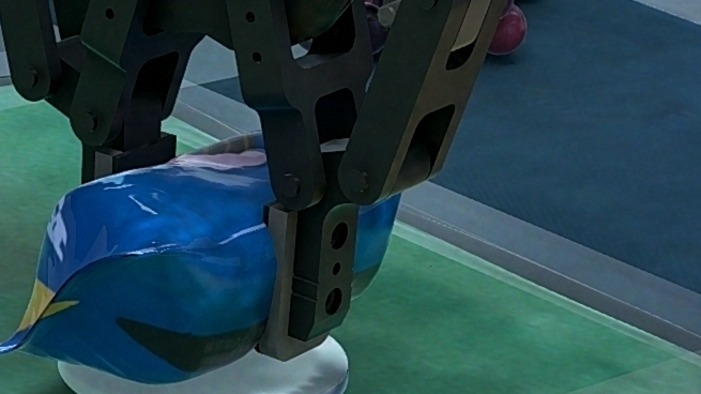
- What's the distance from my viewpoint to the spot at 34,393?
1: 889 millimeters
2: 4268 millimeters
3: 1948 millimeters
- 1
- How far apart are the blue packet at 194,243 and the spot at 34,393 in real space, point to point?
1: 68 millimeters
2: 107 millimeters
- 1
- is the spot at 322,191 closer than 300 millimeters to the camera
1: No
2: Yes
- 1
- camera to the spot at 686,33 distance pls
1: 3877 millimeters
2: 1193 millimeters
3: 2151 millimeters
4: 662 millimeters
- 2
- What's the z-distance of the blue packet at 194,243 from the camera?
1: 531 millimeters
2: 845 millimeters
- 2
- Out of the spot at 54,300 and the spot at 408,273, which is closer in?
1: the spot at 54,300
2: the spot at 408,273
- 1
